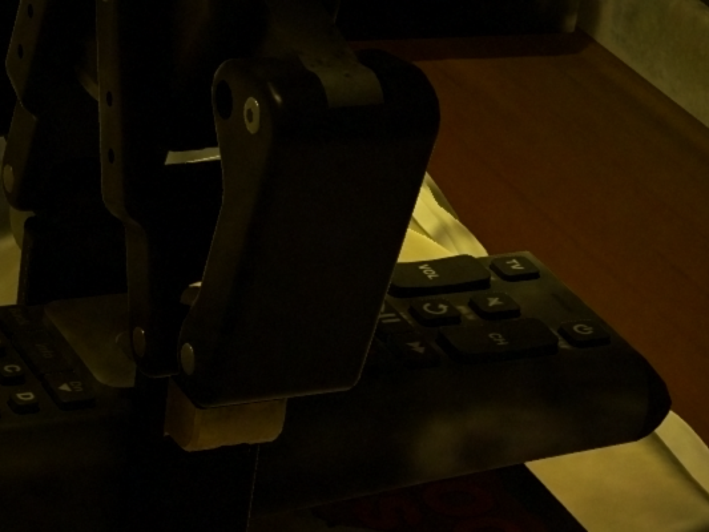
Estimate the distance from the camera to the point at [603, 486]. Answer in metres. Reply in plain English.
Depth: 0.66 m.
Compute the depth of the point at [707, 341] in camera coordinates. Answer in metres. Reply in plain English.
Close to 2.25 m.
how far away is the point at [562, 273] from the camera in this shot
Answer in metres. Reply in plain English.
Its depth is about 2.31 m.
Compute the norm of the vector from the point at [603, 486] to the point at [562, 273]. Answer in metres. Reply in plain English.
About 1.66 m apart.
